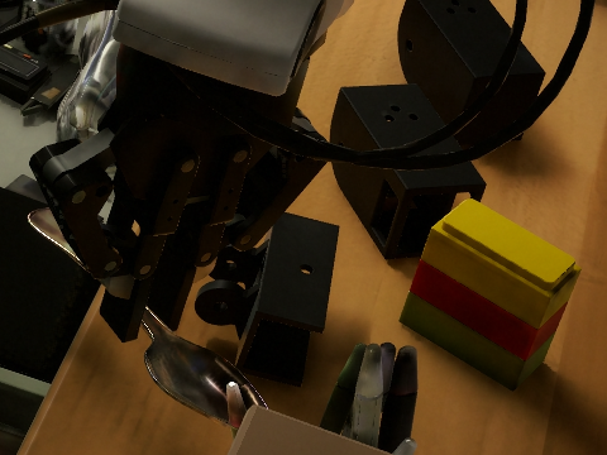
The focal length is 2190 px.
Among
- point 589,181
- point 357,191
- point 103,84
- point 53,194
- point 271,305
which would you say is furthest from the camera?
point 103,84

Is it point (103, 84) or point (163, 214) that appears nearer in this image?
point (163, 214)

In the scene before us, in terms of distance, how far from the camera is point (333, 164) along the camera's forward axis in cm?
110.0

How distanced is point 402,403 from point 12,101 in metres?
0.608

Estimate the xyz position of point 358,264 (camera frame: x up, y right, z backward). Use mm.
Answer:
(-18, 26, -1053)

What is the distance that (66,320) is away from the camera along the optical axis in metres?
1.135

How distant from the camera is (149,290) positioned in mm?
899

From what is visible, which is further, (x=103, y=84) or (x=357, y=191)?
(x=103, y=84)

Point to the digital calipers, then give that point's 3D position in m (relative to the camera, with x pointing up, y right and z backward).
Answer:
(41, 89), at (0.086, -0.162, -1.348)

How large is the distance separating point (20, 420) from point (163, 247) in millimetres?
212

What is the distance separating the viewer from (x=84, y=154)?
839 mm

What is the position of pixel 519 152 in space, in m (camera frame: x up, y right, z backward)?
(0.040, 0.114, -1.162)

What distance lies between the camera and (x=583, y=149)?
1178mm

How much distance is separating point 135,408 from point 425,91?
30.8 centimetres

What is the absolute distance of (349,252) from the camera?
1.059 meters

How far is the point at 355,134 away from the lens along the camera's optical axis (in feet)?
3.528

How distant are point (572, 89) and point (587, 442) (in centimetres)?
29.2

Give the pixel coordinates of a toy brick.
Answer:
[464, 250]

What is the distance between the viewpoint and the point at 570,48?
2.485 ft
